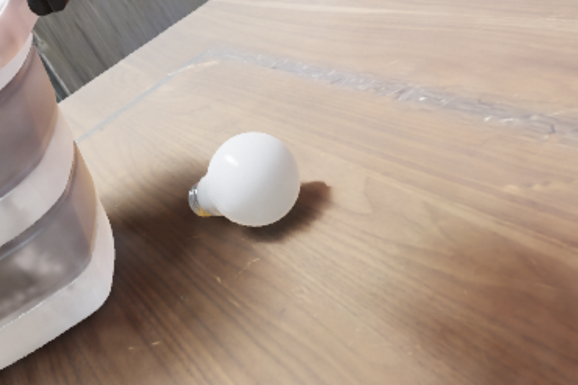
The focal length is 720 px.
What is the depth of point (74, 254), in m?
0.459
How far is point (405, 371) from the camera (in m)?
0.308
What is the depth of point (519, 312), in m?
0.303
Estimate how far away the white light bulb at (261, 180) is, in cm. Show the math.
Physical size ~ 5.9 cm
Edges: (207, 169), (299, 189)
Size in pixels = sqrt((299 - 207)**2 + (189 - 169)**2) = 94 px
Depth = focal length * physical size / size in pixels = 720 * 5.9 / 94 = 45.2 cm
